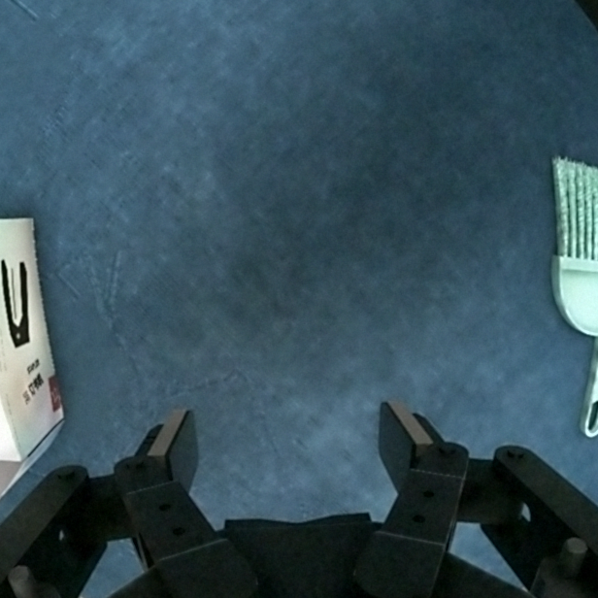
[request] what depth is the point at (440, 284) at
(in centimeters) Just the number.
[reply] 25.1
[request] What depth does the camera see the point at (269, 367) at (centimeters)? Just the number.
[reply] 25.2
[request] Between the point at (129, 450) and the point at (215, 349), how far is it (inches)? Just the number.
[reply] 3.6
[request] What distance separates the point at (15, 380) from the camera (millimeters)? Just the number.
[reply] 198
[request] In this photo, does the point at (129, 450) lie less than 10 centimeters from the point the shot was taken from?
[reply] No.
